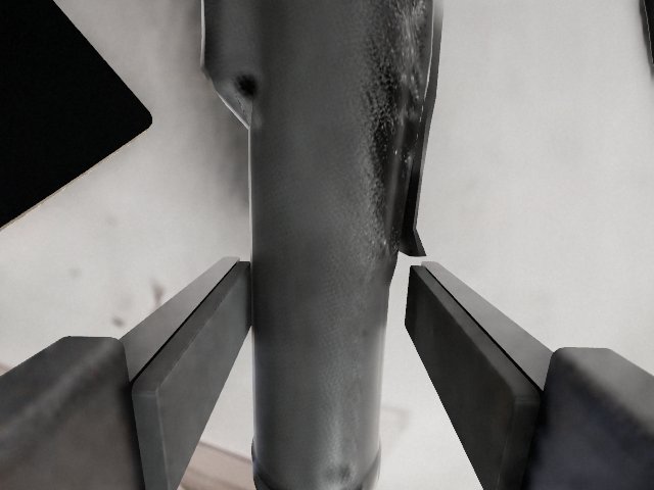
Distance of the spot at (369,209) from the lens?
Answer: That's 64 millimeters.
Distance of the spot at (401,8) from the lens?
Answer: That's 60 millimeters.
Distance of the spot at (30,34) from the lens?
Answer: That's 97 millimeters.
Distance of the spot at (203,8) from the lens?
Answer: That's 61 millimeters.
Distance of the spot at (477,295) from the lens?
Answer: That's 63 millimeters.
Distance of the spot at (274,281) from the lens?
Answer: That's 68 millimeters.
